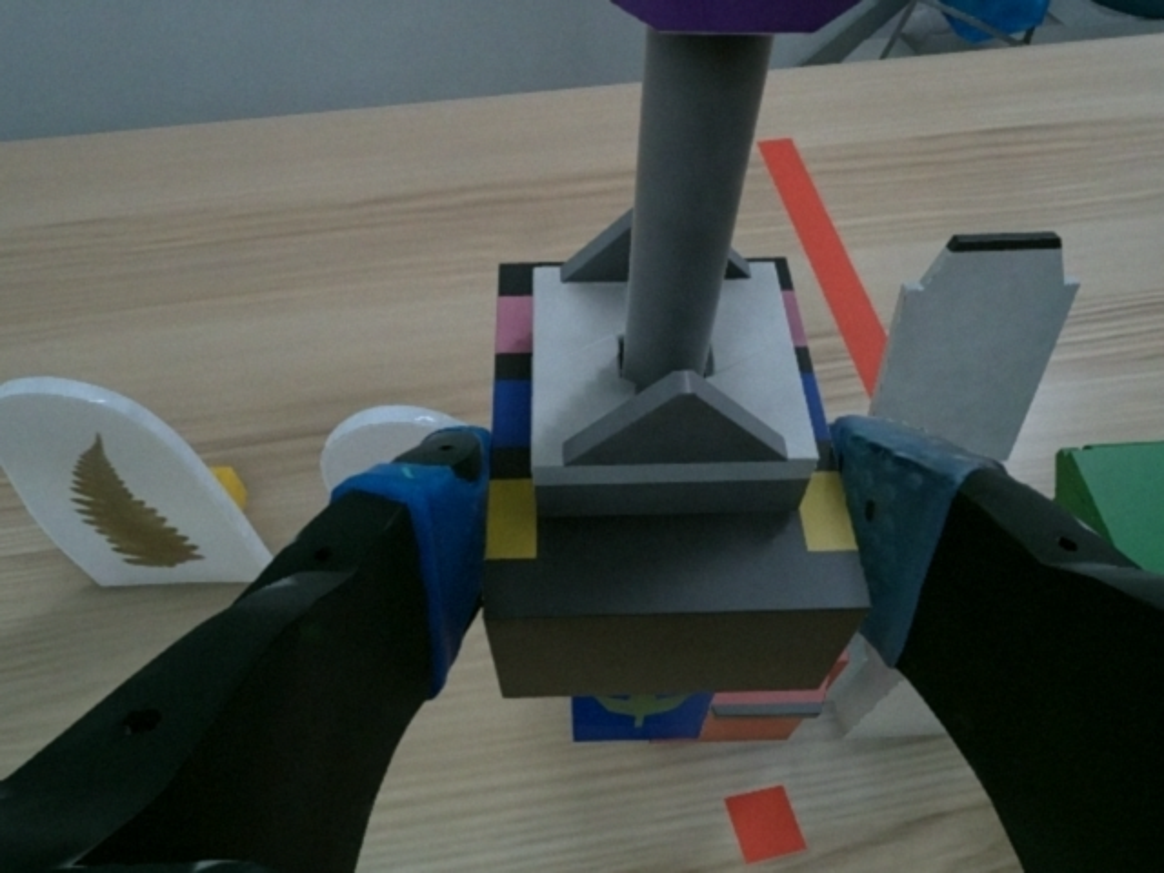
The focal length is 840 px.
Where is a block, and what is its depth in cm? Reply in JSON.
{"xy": [710, 510], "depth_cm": 10.2}
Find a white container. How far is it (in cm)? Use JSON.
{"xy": [941, 341], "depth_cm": 22.7}
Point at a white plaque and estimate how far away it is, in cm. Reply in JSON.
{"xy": [146, 499], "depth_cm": 26.3}
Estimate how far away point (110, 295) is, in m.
0.390
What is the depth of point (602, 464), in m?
0.093
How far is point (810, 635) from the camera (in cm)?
10.1
